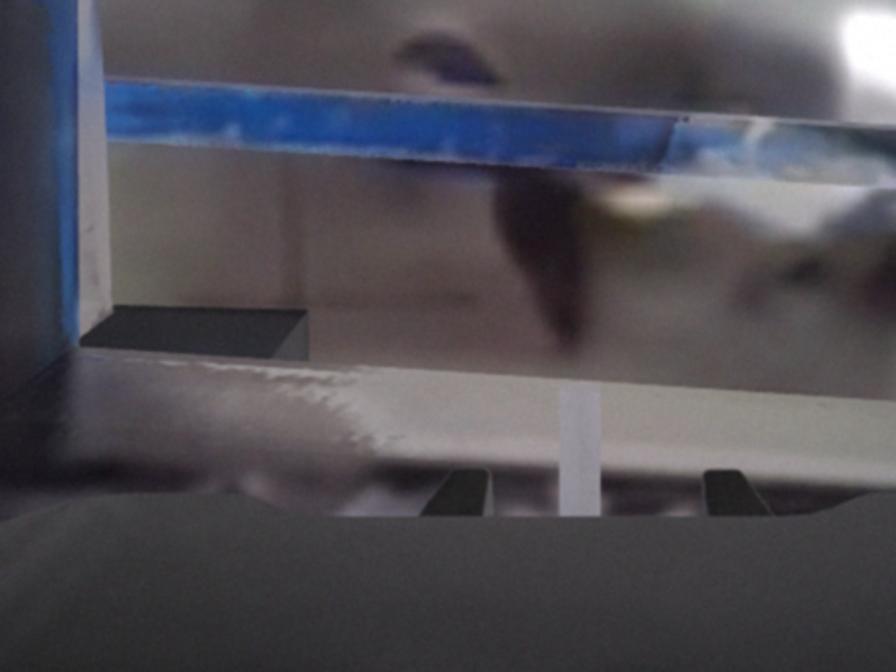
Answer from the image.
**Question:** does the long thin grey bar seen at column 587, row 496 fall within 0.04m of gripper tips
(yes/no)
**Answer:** yes

